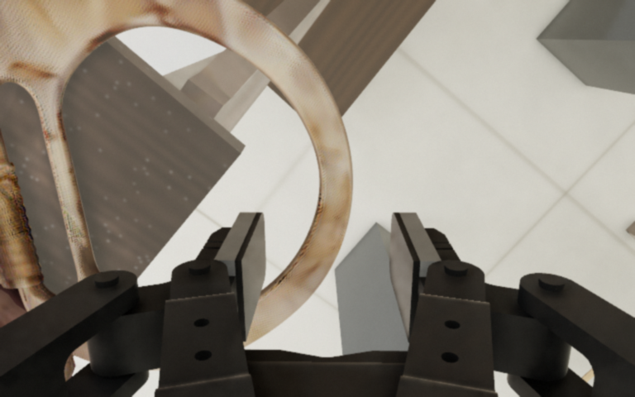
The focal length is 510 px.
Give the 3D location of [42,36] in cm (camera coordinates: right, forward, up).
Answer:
(-9.5, 17.5, 5.6)

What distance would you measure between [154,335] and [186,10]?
0.116m

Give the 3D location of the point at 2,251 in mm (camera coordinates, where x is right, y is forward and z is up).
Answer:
(-123, 198, -20)

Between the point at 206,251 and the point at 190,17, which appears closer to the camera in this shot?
the point at 206,251

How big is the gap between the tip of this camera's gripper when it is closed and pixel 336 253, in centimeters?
5.3

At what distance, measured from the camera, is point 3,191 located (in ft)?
0.627

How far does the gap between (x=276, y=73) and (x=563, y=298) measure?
0.400 ft

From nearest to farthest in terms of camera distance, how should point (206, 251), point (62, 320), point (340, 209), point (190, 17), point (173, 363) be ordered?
point (173, 363)
point (62, 320)
point (206, 251)
point (190, 17)
point (340, 209)

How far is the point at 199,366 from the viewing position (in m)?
0.072

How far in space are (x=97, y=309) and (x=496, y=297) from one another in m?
0.082

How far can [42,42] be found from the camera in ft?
0.577

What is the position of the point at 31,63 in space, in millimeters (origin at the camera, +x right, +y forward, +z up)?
(-100, 178, 47)

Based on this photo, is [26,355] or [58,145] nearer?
[26,355]

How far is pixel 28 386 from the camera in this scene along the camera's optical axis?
0.083 meters

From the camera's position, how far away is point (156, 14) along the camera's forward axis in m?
0.174

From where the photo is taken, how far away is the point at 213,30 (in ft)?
0.579

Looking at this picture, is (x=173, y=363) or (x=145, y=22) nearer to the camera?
(x=173, y=363)

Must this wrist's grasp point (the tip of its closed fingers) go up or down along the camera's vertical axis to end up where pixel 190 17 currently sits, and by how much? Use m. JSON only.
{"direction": "up", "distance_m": 0.077}

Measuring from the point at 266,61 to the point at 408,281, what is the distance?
98mm

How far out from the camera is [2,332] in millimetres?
89

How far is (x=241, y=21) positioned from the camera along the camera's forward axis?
176 millimetres

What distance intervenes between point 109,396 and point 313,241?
0.110m

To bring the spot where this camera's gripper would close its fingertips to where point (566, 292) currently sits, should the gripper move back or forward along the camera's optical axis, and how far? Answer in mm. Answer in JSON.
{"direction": "back", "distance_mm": 50}

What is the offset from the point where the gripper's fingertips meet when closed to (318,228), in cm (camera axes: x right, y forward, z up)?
(-0.3, 4.8, 0.3)

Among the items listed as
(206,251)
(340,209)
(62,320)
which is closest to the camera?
(62,320)

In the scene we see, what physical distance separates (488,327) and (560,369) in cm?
3.6

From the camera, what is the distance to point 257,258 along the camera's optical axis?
0.468 feet
